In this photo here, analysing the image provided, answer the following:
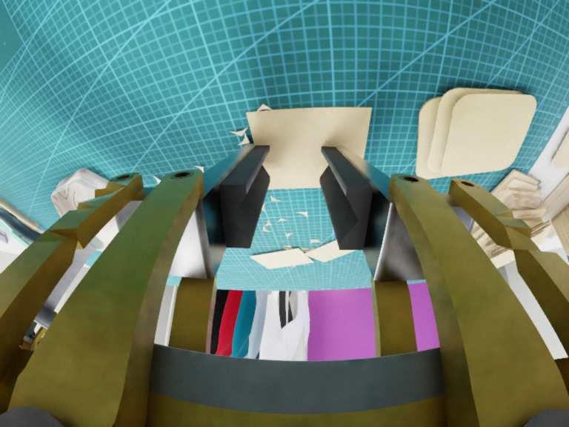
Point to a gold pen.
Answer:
(27, 222)

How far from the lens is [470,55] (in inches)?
2.79

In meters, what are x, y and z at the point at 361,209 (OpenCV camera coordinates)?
(0.021, -0.001, 0.067)

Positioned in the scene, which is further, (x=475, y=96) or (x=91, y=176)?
(x=91, y=176)

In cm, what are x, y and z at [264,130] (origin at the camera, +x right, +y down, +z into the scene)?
(-1.0, -4.2, 11.8)

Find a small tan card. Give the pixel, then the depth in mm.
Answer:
(324,251), 233 mm

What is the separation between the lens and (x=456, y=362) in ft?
0.045

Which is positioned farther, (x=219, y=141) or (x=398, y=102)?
(x=219, y=141)

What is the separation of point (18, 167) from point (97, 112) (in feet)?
0.502

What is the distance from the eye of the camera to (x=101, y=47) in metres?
0.072

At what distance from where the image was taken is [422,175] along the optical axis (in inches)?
5.40

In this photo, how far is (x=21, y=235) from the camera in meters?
0.239

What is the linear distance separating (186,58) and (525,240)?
4.87 inches

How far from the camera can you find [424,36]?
0.070 meters

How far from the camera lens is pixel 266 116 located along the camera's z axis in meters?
0.111

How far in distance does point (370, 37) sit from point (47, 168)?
24.4 centimetres

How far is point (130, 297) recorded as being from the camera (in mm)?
19

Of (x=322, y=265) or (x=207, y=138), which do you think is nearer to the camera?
(x=207, y=138)

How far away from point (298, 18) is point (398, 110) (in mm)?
63
